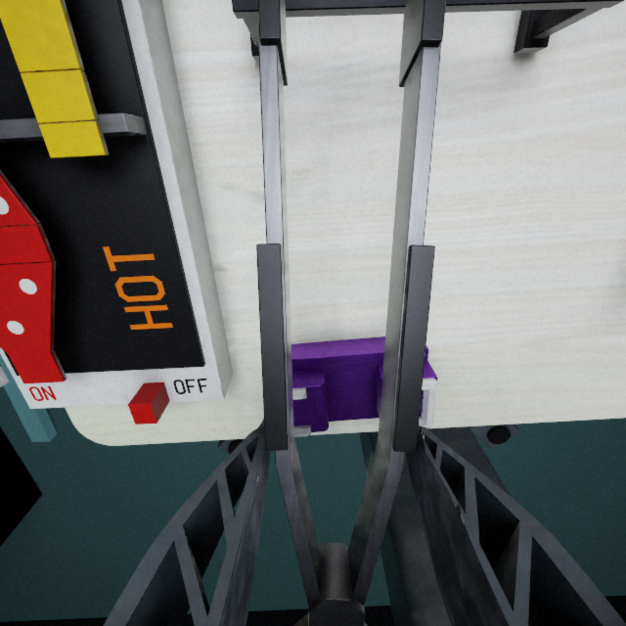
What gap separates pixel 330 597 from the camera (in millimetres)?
87

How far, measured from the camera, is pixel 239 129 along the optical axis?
15.6 centimetres

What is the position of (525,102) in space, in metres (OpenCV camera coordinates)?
(0.099, -0.098, 0.152)

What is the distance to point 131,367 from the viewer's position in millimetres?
178

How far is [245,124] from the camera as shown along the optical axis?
0.508 ft

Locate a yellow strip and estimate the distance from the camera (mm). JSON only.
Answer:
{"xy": [25, 27], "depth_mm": 102}

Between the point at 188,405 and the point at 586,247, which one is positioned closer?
the point at 586,247

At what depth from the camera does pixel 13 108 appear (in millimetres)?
126

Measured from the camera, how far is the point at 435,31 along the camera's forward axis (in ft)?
0.218

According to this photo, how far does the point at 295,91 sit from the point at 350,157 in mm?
38

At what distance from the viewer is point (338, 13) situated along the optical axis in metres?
0.106

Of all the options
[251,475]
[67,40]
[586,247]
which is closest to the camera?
[251,475]

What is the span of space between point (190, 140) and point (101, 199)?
1.96 inches

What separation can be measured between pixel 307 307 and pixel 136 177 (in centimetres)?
10.7

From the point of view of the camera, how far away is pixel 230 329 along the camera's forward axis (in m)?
0.202

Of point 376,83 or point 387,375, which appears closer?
point 387,375

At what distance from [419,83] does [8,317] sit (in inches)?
7.16

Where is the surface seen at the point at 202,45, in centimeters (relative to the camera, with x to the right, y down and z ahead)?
(-4.8, -11.6, 14.2)
